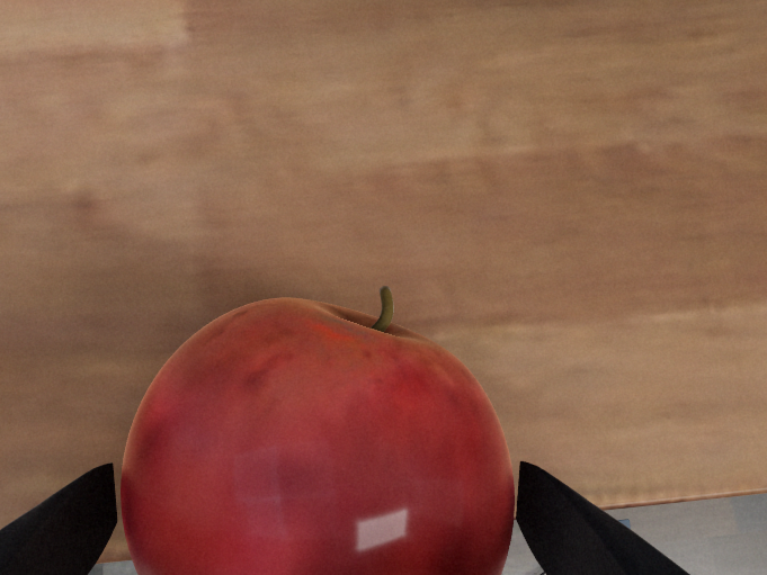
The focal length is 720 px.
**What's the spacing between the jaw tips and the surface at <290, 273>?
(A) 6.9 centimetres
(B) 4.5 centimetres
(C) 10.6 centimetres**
A

